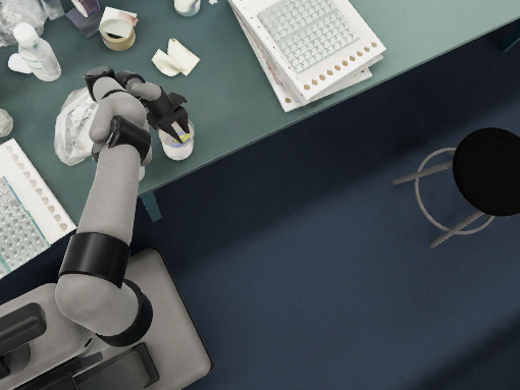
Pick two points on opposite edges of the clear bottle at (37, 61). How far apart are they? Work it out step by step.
Actual size ≈ 7.2 cm
Edges: (28, 66), (53, 54)
Apparent size = √((53 - 28)² + (66 - 54)²) = 28 px
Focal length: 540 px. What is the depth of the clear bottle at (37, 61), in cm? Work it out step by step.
Depth = focal length · actual size / apparent size = 540 · 7.2 / 28 = 138.9 cm
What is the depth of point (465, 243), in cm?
225.7
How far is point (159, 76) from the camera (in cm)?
149.3
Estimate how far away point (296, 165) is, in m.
2.253
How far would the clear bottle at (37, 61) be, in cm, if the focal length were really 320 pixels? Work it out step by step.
Depth = focal length · actual size / apparent size = 320 · 7.2 / 28 = 82.3 cm
